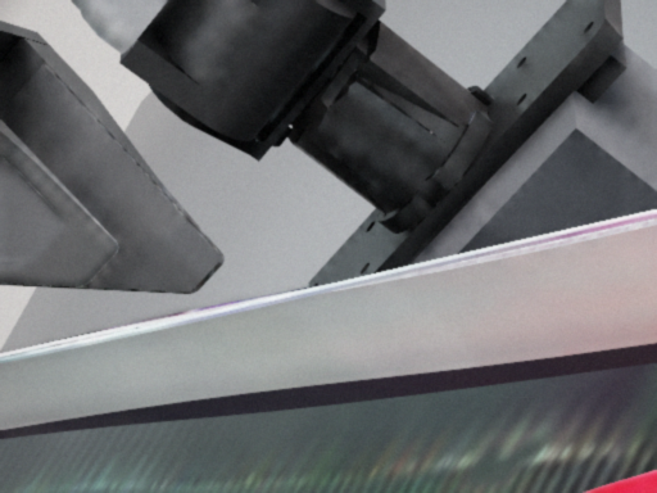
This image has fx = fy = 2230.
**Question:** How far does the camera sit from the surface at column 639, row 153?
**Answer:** Around 34.3 inches

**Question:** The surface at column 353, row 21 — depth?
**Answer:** Around 35.1 inches

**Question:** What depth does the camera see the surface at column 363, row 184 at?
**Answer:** Around 36.0 inches

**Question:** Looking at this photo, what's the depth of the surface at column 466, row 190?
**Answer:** Around 35.3 inches

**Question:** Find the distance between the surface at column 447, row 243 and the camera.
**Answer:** Around 35.0 inches

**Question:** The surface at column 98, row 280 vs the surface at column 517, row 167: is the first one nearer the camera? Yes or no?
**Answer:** Yes

